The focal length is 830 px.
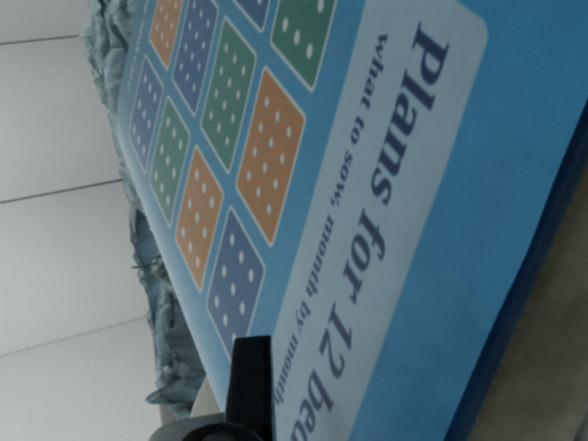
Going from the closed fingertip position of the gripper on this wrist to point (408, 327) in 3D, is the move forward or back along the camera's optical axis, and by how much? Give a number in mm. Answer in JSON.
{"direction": "back", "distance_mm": 27}

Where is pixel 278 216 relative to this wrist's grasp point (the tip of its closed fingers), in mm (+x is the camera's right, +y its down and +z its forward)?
(-31, -30, 26)

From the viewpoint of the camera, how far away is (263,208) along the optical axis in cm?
20.0

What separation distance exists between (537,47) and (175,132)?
17.0 centimetres

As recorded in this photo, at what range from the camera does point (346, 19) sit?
16.2 centimetres

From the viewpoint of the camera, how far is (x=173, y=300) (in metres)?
0.872

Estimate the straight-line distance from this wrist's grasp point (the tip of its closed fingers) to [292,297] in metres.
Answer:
0.035

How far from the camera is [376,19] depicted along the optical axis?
0.496 ft

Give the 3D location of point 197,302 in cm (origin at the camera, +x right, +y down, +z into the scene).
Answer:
(-2.8, 2.4, 24.4)

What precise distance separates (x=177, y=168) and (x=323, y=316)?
10.8 centimetres

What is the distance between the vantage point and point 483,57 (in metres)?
0.121

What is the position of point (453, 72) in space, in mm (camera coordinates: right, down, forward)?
(25, -23, 128)

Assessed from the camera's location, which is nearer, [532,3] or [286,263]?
[532,3]

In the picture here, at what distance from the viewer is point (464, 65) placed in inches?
4.94

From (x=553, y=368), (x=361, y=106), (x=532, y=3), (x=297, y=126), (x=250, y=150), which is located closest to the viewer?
(x=532, y=3)

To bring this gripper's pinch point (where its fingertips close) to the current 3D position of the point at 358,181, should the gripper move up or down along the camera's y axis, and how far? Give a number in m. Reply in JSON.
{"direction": "up", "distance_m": 0.037}

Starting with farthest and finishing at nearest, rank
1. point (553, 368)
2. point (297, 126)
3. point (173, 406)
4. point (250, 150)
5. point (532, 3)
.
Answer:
point (173, 406) → point (250, 150) → point (297, 126) → point (553, 368) → point (532, 3)

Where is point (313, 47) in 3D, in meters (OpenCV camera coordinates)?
(0.004, -0.037, 0.176)

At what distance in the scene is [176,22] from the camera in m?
0.270

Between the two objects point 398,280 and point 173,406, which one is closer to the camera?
point 398,280

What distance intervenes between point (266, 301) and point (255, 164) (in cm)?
3.4

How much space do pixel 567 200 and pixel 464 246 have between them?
2.0 cm

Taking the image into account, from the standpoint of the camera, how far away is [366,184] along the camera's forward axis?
6.05 inches

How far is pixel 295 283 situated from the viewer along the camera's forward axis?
18.2cm

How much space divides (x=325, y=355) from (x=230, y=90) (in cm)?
8.6

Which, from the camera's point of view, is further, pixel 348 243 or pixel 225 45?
pixel 225 45

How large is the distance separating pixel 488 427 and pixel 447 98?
0.054 meters
